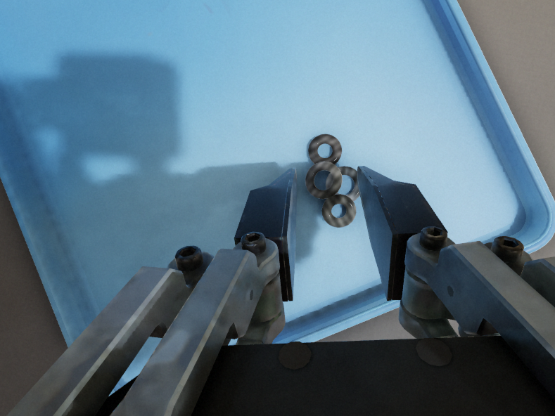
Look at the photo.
Euclidean distance to the metal ring at (311, 149) from fingertips (centimetres): 1.7
Euclidean distance to the point at (169, 195) from fingertips (centimetres): 7.2
